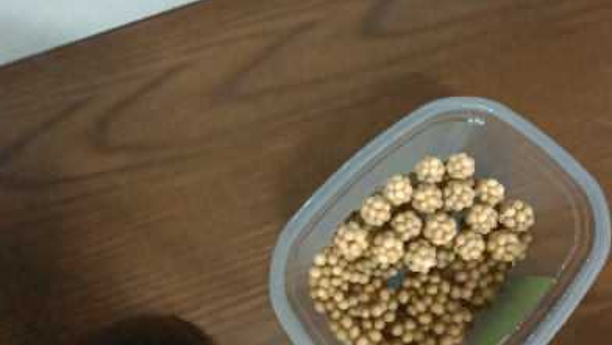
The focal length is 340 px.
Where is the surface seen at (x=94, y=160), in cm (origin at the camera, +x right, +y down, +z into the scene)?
(-16.6, -1.0, 29.0)

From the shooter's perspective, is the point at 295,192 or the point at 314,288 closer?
the point at 314,288

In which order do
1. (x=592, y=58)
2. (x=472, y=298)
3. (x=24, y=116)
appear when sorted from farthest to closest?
(x=24, y=116)
(x=592, y=58)
(x=472, y=298)

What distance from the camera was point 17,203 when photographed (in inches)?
11.29

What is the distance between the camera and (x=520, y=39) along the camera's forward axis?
0.27m

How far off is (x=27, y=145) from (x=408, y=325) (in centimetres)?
32.4

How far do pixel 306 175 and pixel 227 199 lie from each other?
6.2 centimetres

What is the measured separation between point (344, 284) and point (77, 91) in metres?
0.28

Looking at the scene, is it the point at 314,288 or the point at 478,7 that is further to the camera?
the point at 478,7

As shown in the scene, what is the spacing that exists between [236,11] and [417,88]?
0.583 ft

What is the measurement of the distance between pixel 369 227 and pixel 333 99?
0.385 ft

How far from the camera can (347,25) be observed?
0.977ft

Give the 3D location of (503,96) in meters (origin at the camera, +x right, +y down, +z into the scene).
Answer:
(0.156, -0.060, 0.256)

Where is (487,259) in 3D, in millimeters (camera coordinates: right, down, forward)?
(109, 52, 194)

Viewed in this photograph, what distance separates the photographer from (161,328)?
0.785 feet

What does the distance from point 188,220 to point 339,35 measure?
7.70 inches

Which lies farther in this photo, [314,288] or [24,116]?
[24,116]

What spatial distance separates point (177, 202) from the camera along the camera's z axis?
26.7 centimetres

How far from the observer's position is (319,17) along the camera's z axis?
0.30 m

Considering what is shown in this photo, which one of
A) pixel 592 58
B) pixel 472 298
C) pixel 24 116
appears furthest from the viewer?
pixel 24 116

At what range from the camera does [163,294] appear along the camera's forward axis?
0.25 m

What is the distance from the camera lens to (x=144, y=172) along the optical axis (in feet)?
0.92

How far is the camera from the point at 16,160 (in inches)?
11.82
